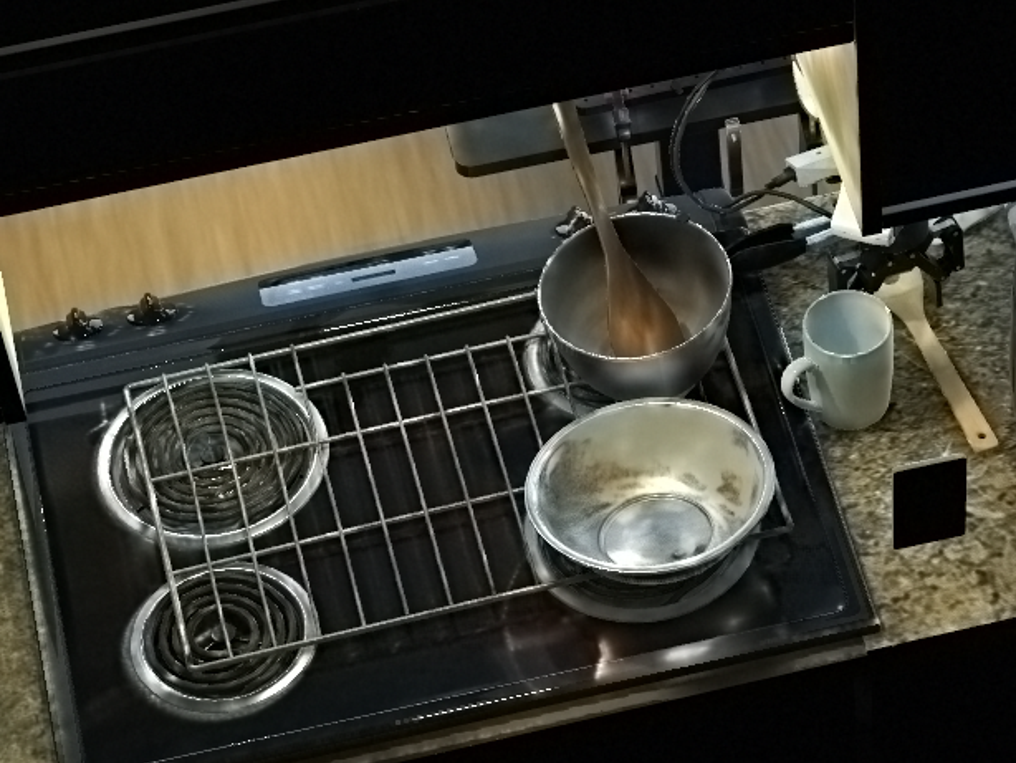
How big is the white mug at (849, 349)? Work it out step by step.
Physical size ≈ 14.2 cm
Edges: (823, 421), (870, 294)
Apparent size = √((870 - 823)² + (421 - 294)²) = 135 px
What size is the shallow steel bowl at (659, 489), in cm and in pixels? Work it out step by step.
Physical size ≈ 24.4 cm
Edges: (524, 490), (773, 490)
Apparent size = 773 - 524 = 249 px
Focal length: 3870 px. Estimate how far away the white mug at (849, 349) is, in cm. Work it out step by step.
Distance = focal length · physical size / apparent size = 3870 · 14.2 / 135 = 407.1 cm
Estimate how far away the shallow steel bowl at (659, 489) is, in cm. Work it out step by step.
Distance = focal length · physical size / apparent size = 3870 · 24.4 / 249 = 379.2 cm
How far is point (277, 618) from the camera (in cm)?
378.9
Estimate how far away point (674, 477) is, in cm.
385.9
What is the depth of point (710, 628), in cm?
378.2
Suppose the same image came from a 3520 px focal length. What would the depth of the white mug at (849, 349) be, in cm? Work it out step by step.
Distance = focal length · physical size / apparent size = 3520 · 14.2 / 135 = 370.3 cm
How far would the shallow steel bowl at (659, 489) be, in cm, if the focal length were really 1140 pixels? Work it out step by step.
Distance = focal length · physical size / apparent size = 1140 · 24.4 / 249 = 111.7 cm
